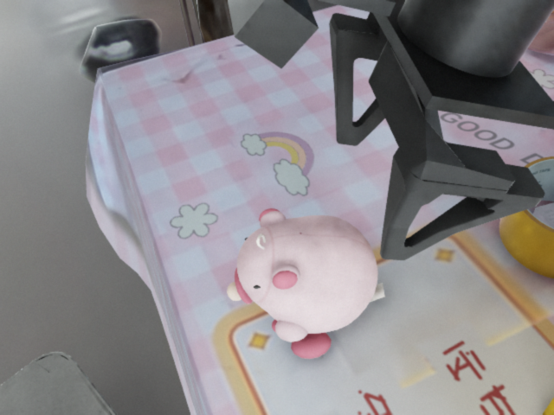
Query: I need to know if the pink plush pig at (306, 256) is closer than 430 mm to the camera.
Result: Yes
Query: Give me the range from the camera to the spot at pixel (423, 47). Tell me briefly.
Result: Roughly 225 mm.
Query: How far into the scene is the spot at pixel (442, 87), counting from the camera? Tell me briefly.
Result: 207 mm or so.
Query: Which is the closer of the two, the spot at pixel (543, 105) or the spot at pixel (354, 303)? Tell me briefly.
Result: I'd say the spot at pixel (543, 105).
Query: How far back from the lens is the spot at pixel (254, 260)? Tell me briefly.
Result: The depth is 312 mm.
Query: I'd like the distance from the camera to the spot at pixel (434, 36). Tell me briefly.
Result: Estimated at 220 mm.
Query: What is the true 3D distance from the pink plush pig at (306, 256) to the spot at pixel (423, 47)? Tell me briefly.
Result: Estimated: 135 mm.
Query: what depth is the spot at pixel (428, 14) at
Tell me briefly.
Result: I'd say 219 mm.
